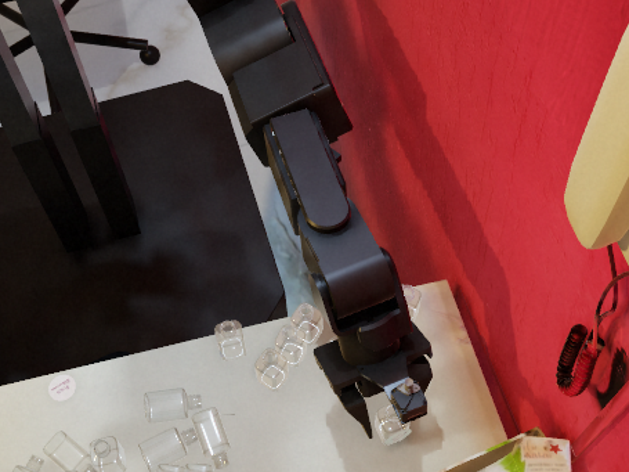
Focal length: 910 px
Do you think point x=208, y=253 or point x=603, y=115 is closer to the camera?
I'd say point x=603, y=115.
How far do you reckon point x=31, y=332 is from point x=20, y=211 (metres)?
About 0.27 m.
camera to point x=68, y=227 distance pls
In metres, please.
About 1.65 m from the camera.
